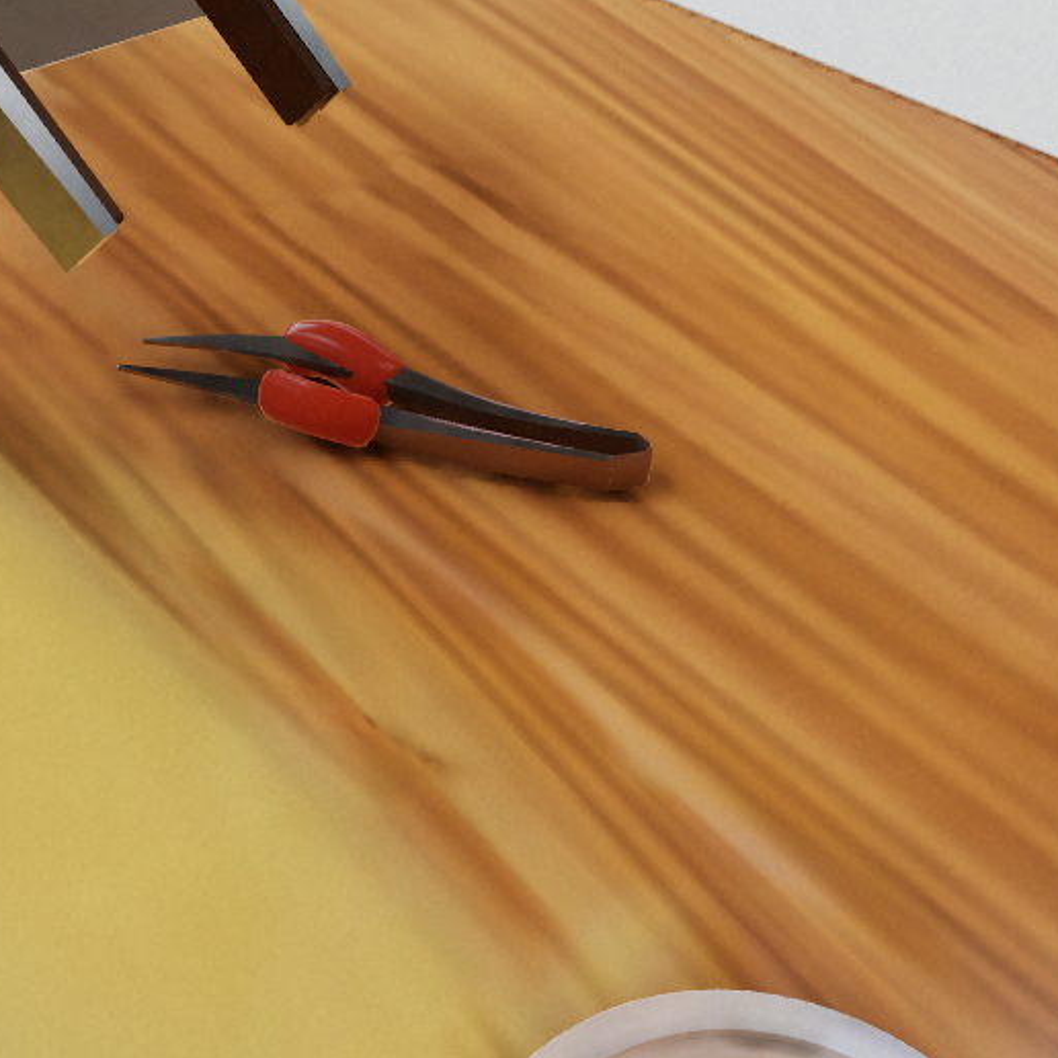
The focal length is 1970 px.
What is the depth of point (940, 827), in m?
0.332
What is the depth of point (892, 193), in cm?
48.5
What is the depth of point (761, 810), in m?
0.332
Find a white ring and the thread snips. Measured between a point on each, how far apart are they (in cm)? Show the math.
White ring: pixel (739, 1046), depth ≈ 28.2 cm
Thread snips: pixel (476, 427), depth ≈ 39.8 cm
Gap across the image ≈ 8.9 cm
Depth gap = 39.8 − 28.2 = 11.6 cm
Total distance = √(gap across the image² + depth gap²) = √(8.9² + 11.6²) = 14.6 cm
